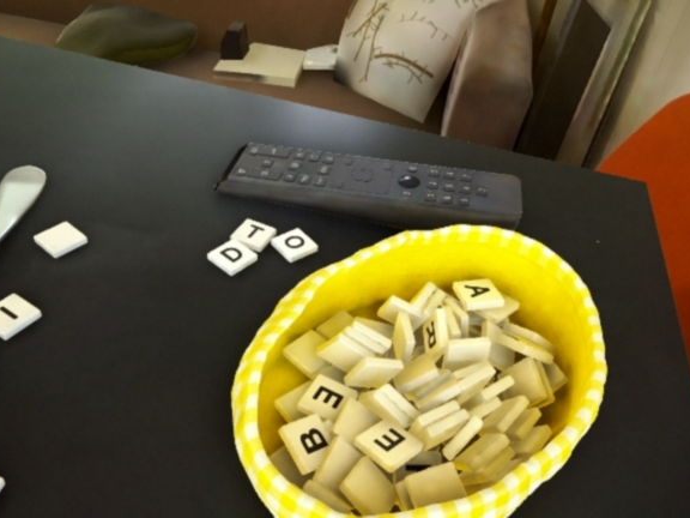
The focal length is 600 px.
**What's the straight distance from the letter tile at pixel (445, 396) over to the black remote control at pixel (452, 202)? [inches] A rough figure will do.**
~5 inches.

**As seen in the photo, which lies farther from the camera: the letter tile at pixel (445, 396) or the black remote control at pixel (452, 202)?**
The black remote control.

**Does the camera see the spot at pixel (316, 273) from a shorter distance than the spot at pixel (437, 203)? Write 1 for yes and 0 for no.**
1

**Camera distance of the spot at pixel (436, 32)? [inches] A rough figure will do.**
~52 inches.

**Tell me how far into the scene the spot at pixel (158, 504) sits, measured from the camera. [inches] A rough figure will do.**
~9 inches.

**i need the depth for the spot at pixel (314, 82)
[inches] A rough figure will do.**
~60 inches.

